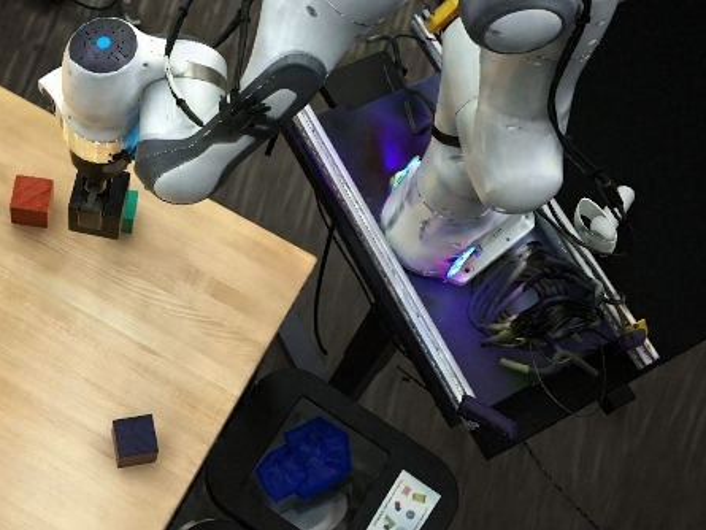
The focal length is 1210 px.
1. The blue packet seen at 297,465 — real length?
0.18 metres
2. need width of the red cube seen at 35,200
0.05 metres
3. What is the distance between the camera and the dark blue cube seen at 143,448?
1.49 metres
